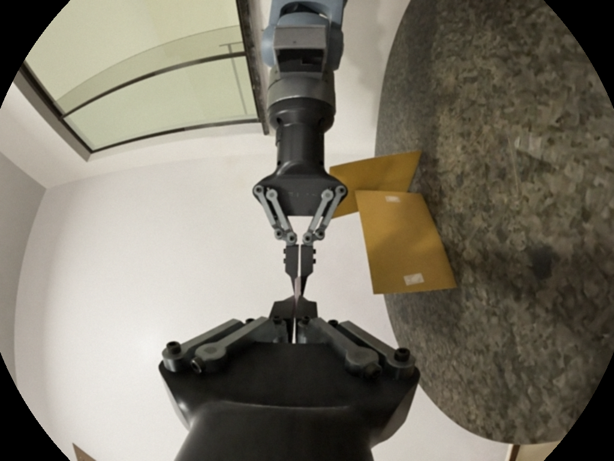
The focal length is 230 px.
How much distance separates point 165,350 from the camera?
6.1cm

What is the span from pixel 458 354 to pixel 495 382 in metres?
0.084

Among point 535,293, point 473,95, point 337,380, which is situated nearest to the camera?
point 337,380

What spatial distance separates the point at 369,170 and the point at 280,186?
199 millimetres

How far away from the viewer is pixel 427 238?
0.316 meters

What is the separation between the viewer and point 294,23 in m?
0.171

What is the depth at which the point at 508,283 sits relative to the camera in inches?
6.58

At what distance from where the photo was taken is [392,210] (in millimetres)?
352

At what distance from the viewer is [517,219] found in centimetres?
15.8

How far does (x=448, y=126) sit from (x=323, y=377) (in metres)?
0.355

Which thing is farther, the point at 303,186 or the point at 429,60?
the point at 429,60

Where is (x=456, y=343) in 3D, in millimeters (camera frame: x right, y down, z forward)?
(210, 159, 246)

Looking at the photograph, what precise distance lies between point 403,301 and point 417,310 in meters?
0.068

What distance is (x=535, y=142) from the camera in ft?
0.400

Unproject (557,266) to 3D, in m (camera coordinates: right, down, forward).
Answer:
(0.211, 0.030, 0.105)

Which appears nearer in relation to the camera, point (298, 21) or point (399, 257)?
point (298, 21)

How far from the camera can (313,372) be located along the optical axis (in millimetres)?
66

